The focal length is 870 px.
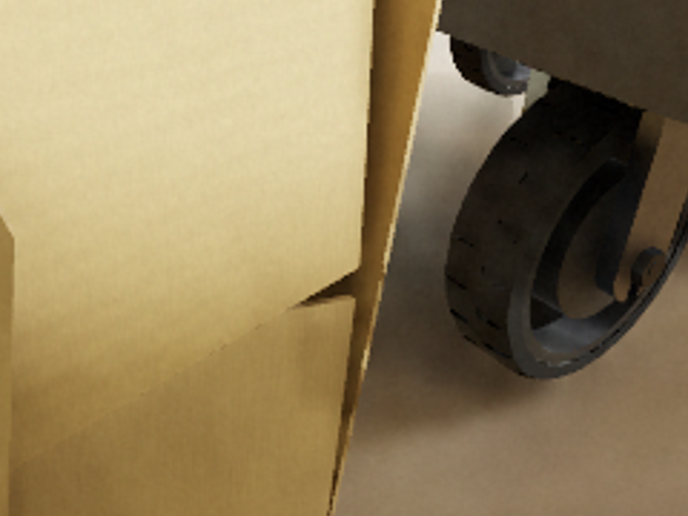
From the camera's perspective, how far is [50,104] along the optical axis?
166mm

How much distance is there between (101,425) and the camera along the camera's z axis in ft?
0.681

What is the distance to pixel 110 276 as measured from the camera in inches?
7.64

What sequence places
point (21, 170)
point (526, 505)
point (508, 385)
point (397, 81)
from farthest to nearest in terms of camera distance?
point (508, 385) > point (526, 505) > point (397, 81) > point (21, 170)

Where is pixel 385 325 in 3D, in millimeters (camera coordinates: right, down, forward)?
(26, 44, 561)

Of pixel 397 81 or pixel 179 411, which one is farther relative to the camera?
pixel 397 81

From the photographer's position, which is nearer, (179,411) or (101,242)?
(101,242)

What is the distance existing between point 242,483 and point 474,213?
206 millimetres

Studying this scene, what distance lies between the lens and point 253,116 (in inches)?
8.68

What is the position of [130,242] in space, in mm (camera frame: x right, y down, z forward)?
(-49, -4, 196)

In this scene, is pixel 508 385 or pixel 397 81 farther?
pixel 508 385

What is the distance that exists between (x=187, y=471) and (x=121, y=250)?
8.1cm

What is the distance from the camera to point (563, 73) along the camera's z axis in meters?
0.355

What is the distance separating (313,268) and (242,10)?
8.6 centimetres

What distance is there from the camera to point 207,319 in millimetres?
229

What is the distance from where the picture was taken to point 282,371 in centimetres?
26.9

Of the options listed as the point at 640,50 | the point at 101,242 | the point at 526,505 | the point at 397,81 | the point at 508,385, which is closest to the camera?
the point at 101,242

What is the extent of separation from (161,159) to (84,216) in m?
0.024

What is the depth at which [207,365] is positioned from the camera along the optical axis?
0.235 metres

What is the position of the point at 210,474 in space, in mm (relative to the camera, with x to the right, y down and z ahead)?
(-40, 65, 256)

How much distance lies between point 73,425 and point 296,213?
0.087m

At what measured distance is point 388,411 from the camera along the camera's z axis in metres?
0.483

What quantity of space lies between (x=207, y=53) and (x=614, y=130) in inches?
10.51
